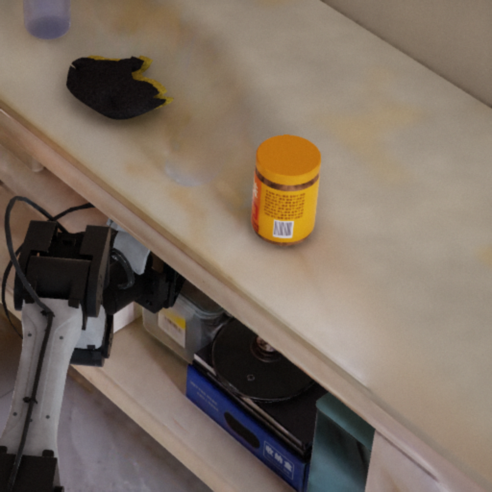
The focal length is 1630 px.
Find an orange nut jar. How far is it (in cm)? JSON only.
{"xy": [295, 213], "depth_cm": 190.7}
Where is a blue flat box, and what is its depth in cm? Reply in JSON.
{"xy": [270, 445], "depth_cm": 212.6}
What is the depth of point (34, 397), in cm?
167.7
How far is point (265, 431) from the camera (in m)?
2.12
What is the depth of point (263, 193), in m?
1.90
